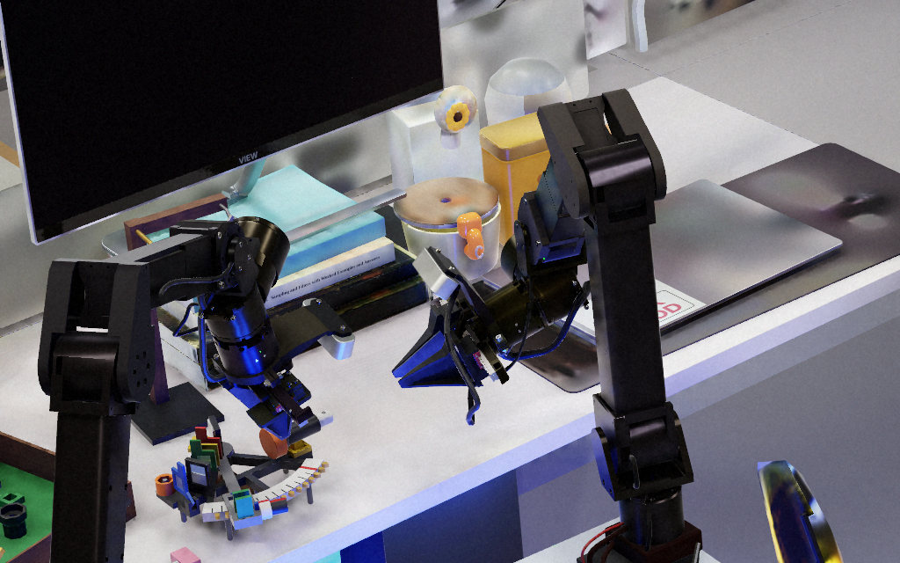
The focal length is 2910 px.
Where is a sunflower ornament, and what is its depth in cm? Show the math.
Position in the image: (452, 112)
Endpoints: (434, 107), (469, 124)
Size in pixels = sqrt((469 - 434)^2 + (124 - 107)^2) = 39 px
Real size: about 4.7 cm
Distance = focal length * real size / size in pixels = 2910 * 4.7 / 39 = 350.7 cm
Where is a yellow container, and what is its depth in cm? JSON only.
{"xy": [508, 138], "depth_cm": 333.1}
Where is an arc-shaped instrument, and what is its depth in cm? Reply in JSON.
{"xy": [194, 488], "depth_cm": 288.3}
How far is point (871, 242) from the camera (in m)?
3.313
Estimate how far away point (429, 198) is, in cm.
333.9
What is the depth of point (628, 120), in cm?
266.5
